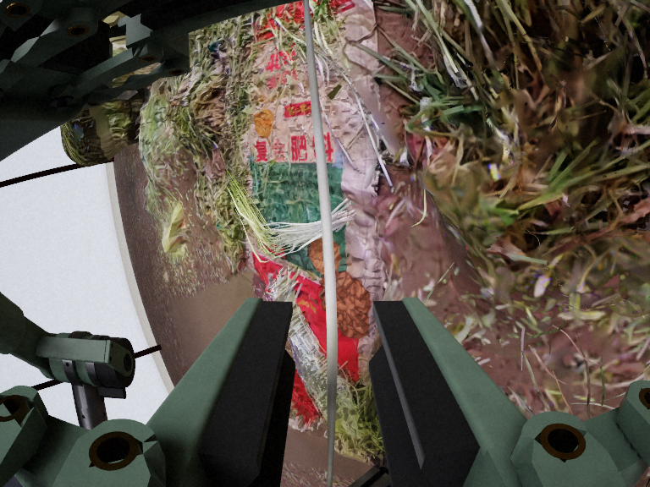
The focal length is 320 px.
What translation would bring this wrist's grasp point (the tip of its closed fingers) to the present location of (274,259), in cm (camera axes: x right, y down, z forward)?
(-15.3, 2.4, 88.1)

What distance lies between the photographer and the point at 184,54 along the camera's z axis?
95mm

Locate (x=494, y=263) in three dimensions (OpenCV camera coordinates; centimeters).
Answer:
(21.8, 2.6, 37.7)

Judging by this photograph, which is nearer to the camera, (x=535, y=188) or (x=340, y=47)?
(x=535, y=188)

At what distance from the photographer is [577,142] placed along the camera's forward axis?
0.237 meters

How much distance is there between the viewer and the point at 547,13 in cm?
18.8

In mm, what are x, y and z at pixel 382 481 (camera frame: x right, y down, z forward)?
(68, 282, 307)

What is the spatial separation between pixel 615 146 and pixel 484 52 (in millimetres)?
161

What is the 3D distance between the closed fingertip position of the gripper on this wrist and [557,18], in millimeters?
322

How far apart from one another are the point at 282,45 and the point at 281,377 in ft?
2.606

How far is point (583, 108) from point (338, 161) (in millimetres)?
500

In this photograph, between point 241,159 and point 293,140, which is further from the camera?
point 241,159

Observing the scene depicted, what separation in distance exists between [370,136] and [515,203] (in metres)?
0.331

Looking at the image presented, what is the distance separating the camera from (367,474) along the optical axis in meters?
0.321

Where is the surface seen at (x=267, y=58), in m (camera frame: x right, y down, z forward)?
(-0.153, -0.494, 0.761)

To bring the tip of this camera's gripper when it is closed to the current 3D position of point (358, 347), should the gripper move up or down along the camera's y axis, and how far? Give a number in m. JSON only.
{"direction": "down", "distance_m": 0.219}

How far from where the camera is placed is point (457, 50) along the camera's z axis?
0.923 feet

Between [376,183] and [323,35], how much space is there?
0.334 metres

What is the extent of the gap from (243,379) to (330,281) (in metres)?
0.030

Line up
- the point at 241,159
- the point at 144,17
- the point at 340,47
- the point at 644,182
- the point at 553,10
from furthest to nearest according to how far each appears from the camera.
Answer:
1. the point at 241,159
2. the point at 340,47
3. the point at 644,182
4. the point at 553,10
5. the point at 144,17

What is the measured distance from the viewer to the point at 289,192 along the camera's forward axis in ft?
2.704

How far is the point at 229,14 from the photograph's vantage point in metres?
0.074

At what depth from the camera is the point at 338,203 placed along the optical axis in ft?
2.218

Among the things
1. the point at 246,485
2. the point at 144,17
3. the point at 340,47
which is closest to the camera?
the point at 246,485

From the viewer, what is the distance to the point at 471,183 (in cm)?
34.2

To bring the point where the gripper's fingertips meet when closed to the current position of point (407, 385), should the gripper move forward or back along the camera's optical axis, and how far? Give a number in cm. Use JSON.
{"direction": "back", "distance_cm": 3.4}

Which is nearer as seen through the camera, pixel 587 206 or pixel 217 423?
pixel 217 423
